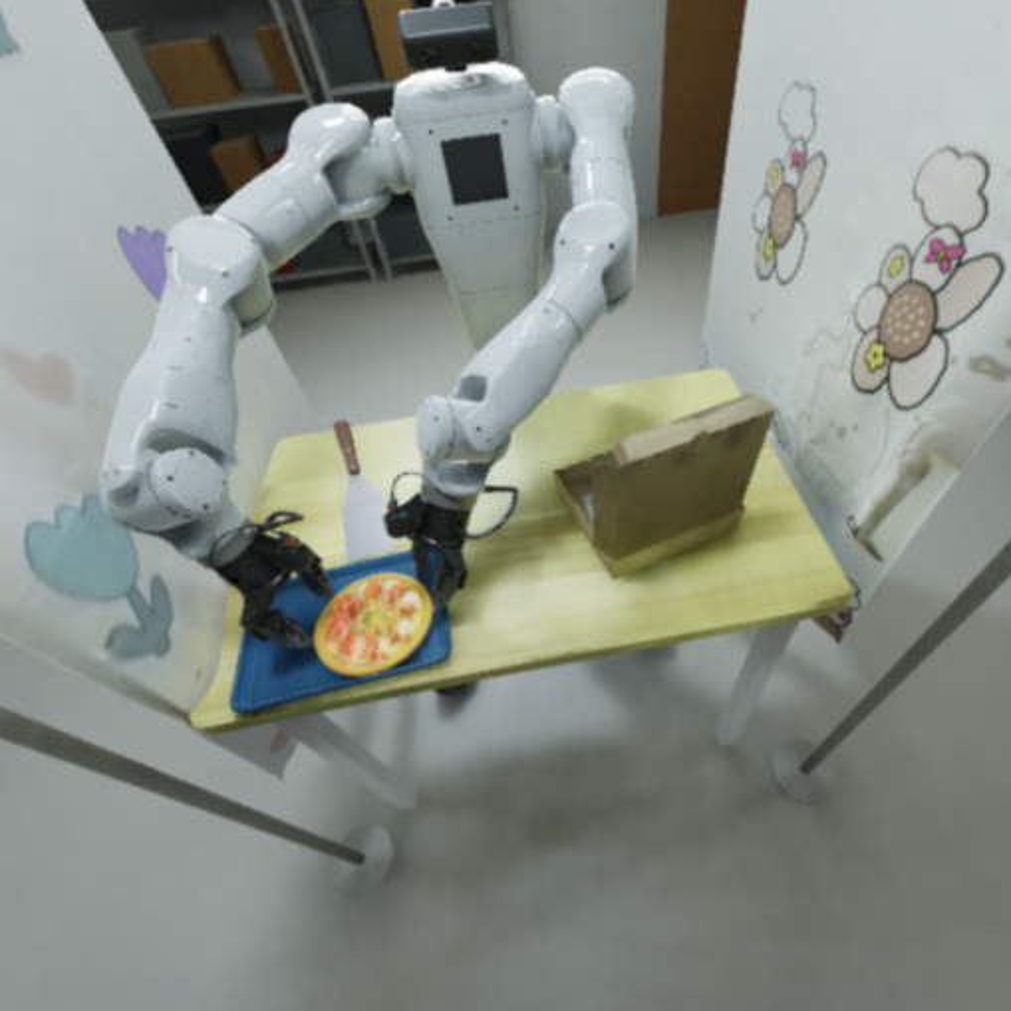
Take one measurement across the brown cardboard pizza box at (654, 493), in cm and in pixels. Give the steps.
True size ~ 30.0 cm
Edges: (578, 526), (762, 448)
Size in the image = sqrt((762 - 578)**2 + (526 - 448)**2) = 200 px
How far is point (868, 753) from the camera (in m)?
1.275
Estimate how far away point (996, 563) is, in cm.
59.7
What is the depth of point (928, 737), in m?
1.288
